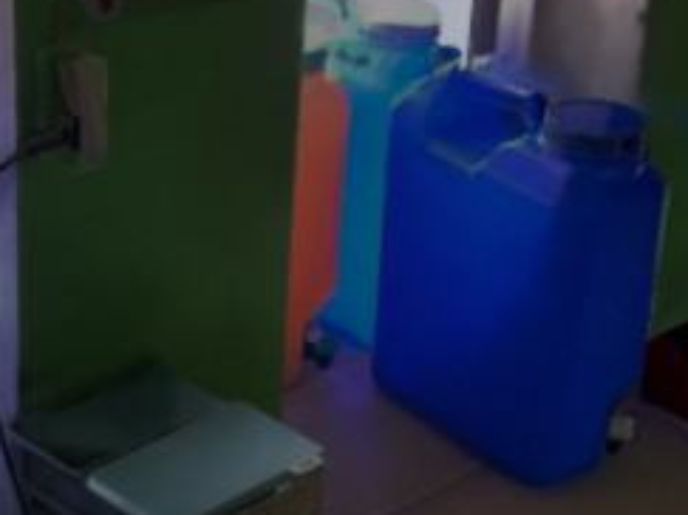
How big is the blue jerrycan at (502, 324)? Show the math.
Real size ≈ 41.3 cm
Edges: (482, 457), (539, 90)
Size in pixels = √((539 − 482)² + (457 − 90)²) = 371 px
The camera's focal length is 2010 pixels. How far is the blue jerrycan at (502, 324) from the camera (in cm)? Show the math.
Depth = focal length × real size ÷ size in pixels = 2010 × 41.3 ÷ 371 = 223.8 cm
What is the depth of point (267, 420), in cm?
174.8
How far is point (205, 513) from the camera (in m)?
1.615
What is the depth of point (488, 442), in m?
2.245
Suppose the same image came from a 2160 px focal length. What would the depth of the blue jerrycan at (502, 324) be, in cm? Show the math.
Depth = focal length × real size ÷ size in pixels = 2160 × 41.3 ÷ 371 = 240.5 cm
